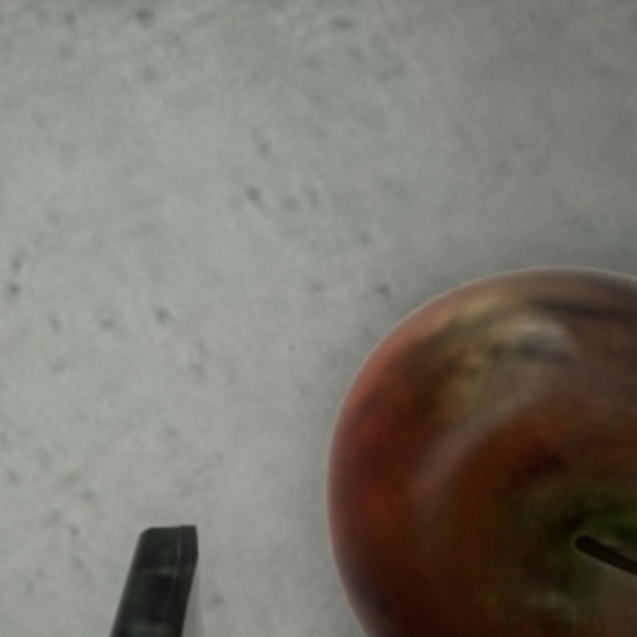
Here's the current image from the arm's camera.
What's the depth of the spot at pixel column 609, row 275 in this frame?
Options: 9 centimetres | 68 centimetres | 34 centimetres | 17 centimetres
17 centimetres
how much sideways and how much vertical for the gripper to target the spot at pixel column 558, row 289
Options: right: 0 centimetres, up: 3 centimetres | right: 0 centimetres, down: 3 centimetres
right: 0 centimetres, up: 3 centimetres
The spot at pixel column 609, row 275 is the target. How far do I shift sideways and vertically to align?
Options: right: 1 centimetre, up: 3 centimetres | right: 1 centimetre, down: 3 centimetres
right: 1 centimetre, up: 3 centimetres
